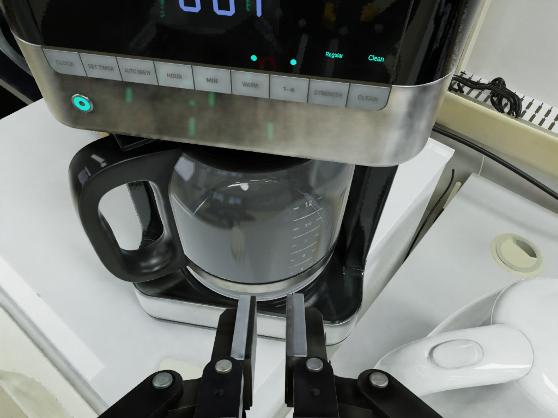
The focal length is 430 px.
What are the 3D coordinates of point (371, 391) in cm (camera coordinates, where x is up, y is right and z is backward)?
(-5.2, 2.7, -12.3)

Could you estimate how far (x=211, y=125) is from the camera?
0.199 m

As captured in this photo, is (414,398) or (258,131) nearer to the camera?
(414,398)

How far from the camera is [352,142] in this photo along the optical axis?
0.194 meters

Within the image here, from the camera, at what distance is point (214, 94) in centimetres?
18.5

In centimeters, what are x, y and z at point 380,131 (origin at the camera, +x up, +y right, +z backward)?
(3.4, 4.4, -18.7)

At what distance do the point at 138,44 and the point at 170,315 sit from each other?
0.857 feet

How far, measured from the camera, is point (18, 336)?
1.253 ft

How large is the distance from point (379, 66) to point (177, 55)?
0.080 metres

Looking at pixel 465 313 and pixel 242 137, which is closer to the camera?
pixel 242 137

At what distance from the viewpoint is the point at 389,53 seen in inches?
6.26

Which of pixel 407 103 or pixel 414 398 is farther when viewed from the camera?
pixel 407 103

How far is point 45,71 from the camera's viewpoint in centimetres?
19.1

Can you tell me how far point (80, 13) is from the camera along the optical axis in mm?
166

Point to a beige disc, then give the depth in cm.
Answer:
(520, 260), 59.6 cm

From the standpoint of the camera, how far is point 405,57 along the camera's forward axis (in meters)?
0.159

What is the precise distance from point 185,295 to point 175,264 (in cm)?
3.5

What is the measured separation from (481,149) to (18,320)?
0.559 metres
